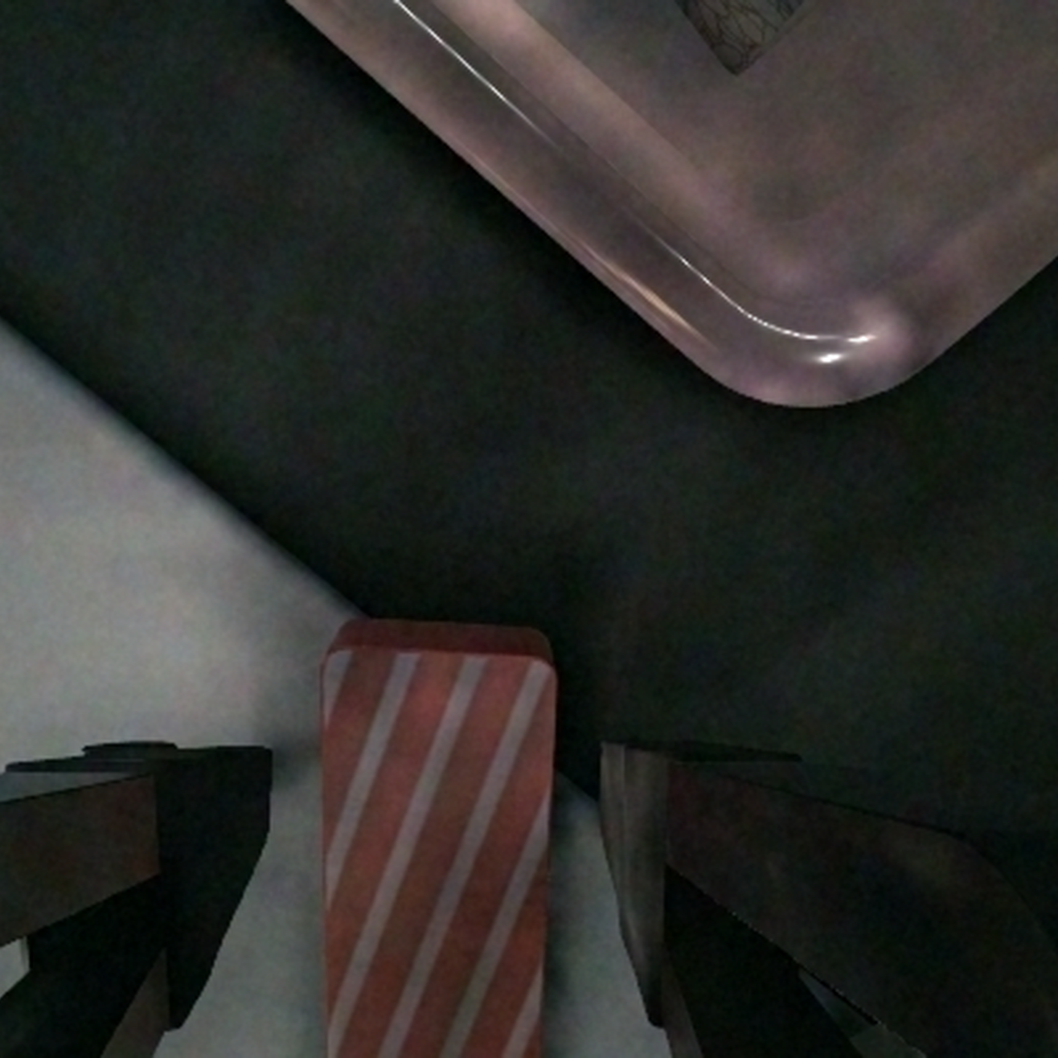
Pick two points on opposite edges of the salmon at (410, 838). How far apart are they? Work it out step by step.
Actual span ≈ 2.4 cm
Endpoints: (322, 838), (549, 838)
Span in the image = 549 − 322 = 227 px
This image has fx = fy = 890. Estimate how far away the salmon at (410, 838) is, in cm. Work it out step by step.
Distance from the camera = focal length × actual span ÷ span in the image = 890 × 2.4 ÷ 227 = 9.4 cm
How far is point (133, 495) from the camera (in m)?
0.100
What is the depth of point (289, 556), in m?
0.105
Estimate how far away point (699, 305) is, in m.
0.090
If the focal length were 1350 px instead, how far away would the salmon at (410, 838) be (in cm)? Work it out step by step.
Distance from the camera = focal length × actual span ÷ span in the image = 1350 × 2.4 ÷ 227 = 14.3 cm
